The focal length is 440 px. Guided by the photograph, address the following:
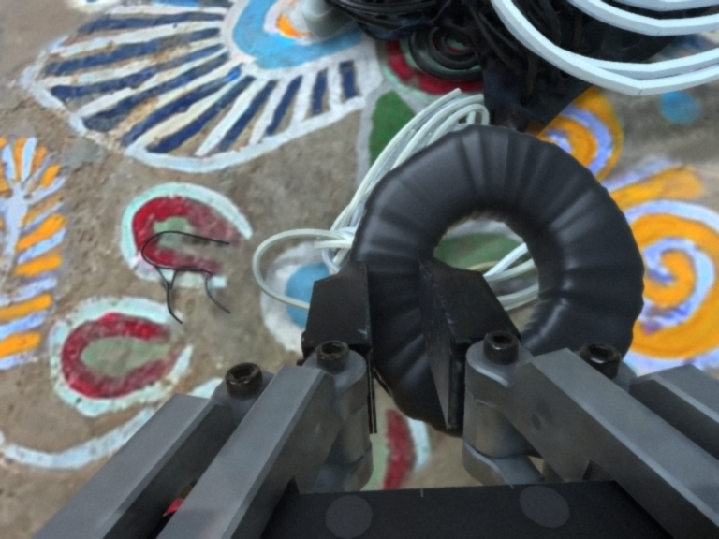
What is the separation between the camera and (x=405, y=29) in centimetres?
27.2

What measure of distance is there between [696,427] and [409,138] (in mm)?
228

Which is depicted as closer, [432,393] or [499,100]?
[432,393]

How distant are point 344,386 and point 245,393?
1.4 cm

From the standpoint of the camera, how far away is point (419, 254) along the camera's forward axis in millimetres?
116

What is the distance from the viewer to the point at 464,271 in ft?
0.321

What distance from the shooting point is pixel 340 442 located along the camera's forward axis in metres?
0.068

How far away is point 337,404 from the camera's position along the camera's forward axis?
0.198ft

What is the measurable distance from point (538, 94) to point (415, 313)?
0.648 ft

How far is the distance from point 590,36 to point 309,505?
0.946ft

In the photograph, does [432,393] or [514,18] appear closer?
[432,393]

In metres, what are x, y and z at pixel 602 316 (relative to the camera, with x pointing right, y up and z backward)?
(0.063, -0.012, -0.114)

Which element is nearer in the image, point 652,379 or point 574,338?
point 652,379

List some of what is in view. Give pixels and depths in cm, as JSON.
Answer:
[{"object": "white cable coil", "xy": [628, 72], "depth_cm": 20.6}]

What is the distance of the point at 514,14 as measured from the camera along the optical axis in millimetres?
203

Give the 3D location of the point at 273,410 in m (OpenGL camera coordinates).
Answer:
(-0.010, -0.016, -0.049)

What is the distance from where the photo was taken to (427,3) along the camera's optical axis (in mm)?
253

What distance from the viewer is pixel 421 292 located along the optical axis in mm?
108
